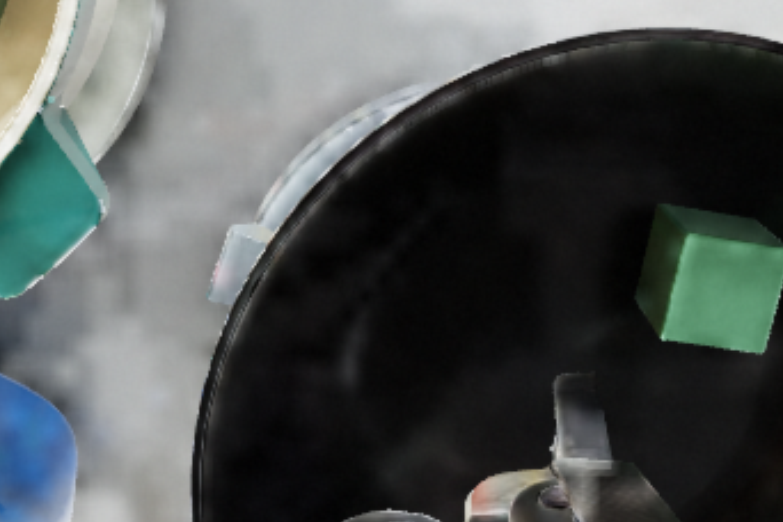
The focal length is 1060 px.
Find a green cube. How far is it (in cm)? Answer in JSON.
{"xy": [699, 250], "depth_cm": 23.2}
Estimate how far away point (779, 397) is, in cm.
27.2
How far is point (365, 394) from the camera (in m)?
0.252
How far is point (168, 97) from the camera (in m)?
0.262
